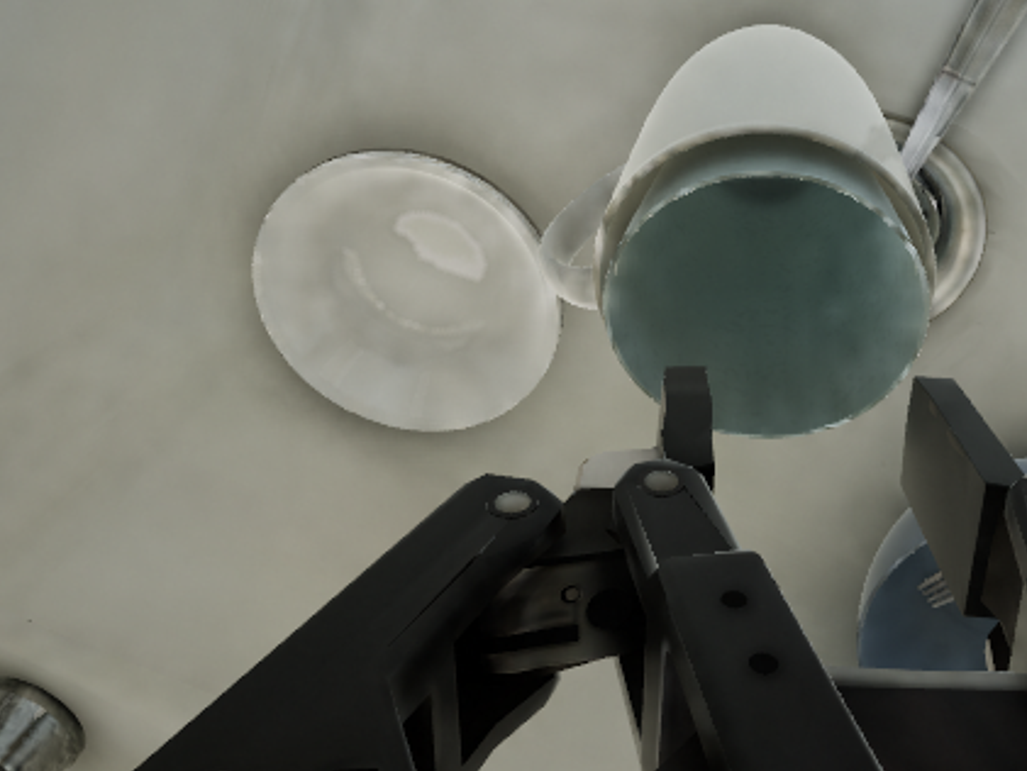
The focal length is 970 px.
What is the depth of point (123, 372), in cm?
40.8
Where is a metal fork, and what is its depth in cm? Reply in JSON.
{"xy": [991, 30], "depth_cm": 37.0}
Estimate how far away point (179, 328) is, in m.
0.440
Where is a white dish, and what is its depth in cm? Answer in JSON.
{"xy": [391, 335], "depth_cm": 46.6}
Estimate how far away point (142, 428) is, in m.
0.408
